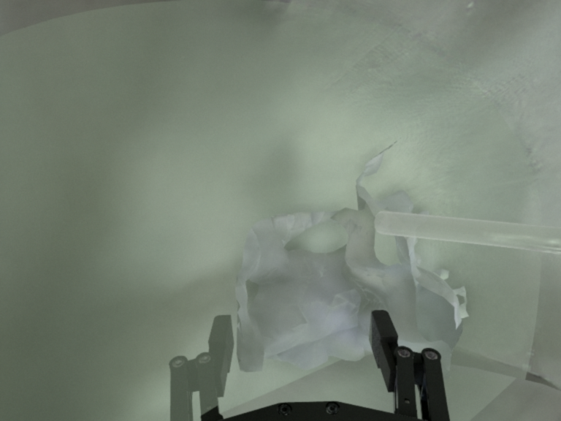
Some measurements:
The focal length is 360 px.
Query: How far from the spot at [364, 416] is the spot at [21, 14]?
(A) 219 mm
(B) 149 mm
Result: B
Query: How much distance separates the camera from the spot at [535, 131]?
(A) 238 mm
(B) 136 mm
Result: A
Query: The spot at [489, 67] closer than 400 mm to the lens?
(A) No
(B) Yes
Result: B
